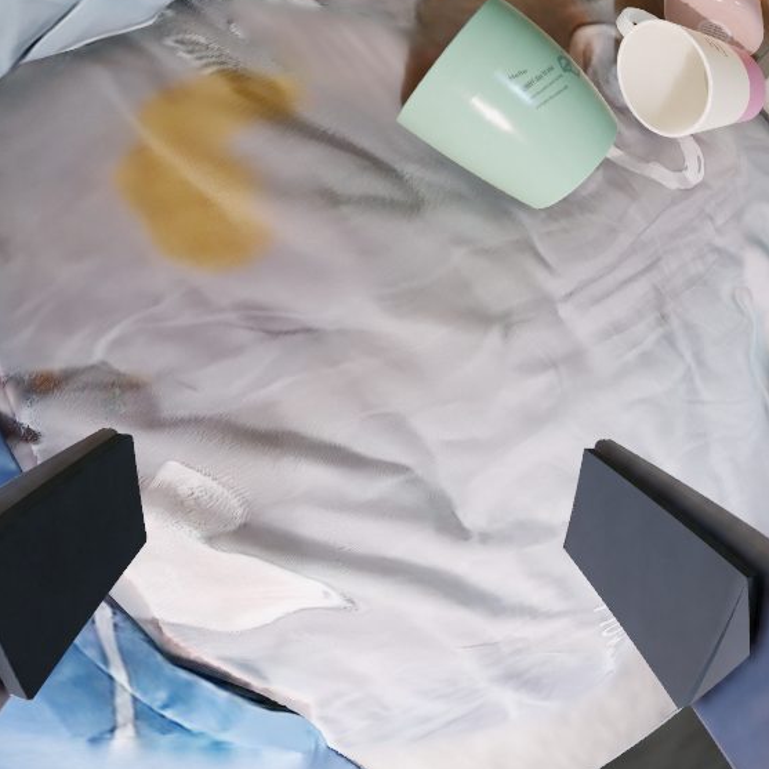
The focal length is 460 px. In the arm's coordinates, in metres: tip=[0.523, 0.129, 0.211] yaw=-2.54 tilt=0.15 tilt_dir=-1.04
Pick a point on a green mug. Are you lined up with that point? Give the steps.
Green mug: pixel (504, 90)
Spot straight below the gripper: (346, 405)
Gap right in the picture ≈ 0.066 m
Gap up in the picture ≈ 0.144 m
Picture right, in the arm's axes = (cos(yaw), sin(yaw)) = (cos(-2.54), sin(-2.54)) = (-0.824, -0.566)
Picture up, in the arm's axes = (-sin(yaw), cos(yaw)) = (0.566, -0.824)
Move = gap right × picture right + gap up × picture up = 0.066 × (-0.824, -0.566) + 0.144 × (0.566, -0.824) = (0.027, -0.156) m
Goal = tip + move = (0.523, 0.129) + (0.027, -0.156) = (0.550, -0.027) m
Length of the move = √(0.027² + (-0.156)²) = 0.158 m
Lined up (within 0.02 m)? 0.158 ≥ 0.02, so no
